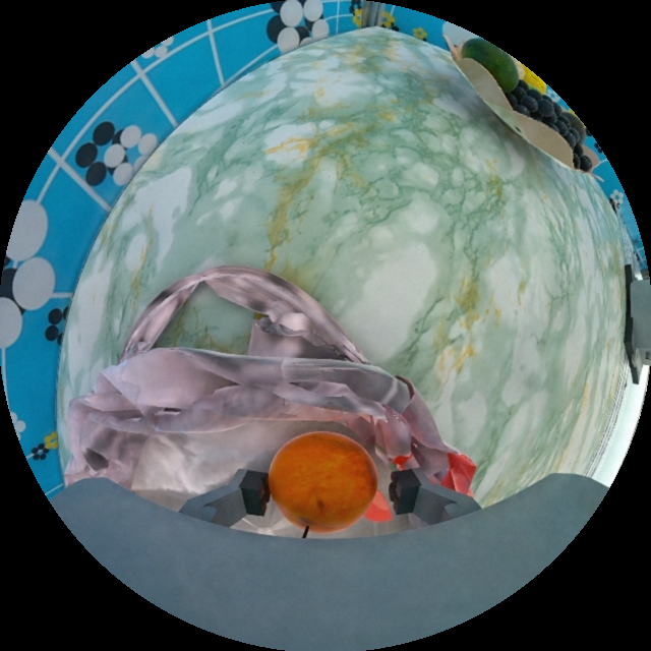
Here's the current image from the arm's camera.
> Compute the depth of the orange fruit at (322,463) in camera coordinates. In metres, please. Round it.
0.08 metres
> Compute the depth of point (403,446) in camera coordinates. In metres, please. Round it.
0.08 metres
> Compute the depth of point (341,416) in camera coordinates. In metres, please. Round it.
0.10 metres
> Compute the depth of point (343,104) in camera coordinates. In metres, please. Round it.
0.13 metres
